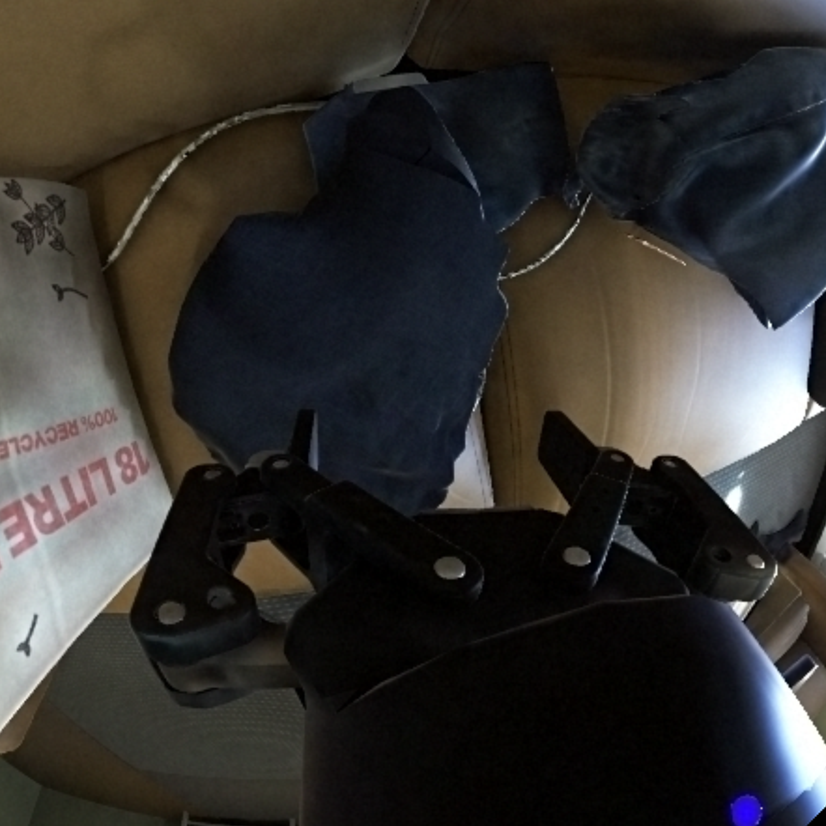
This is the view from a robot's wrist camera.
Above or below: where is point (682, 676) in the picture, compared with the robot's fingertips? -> Below
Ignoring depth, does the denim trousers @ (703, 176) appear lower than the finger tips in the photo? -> No
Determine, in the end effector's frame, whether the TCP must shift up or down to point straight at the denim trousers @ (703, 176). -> Up
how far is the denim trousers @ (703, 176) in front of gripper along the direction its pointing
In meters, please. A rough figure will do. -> 0.06 meters
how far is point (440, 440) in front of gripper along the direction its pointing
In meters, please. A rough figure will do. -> 0.13 meters
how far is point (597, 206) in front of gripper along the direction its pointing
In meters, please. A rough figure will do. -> 0.19 meters
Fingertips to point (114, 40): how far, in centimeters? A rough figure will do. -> 23 centimeters
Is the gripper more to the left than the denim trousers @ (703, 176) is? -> Yes
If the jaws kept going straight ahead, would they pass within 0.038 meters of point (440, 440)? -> No
